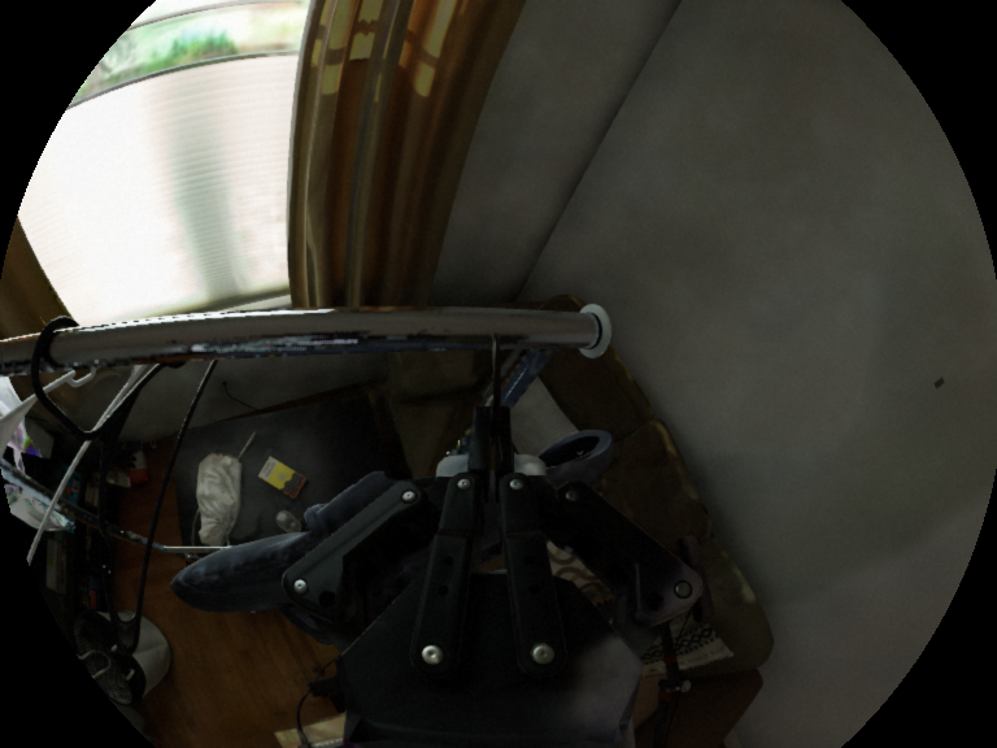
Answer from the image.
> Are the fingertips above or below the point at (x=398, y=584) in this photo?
In the photo, the fingertips are above the point at (x=398, y=584).
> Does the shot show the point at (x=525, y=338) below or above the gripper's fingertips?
In the shot, the point at (x=525, y=338) is above the gripper's fingertips.
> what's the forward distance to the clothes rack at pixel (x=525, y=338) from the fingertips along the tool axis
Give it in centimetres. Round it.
The clothes rack at pixel (x=525, y=338) lies ahead of the gripper tips, along the gripper axis, by 6cm.
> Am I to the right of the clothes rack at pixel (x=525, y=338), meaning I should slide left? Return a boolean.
False
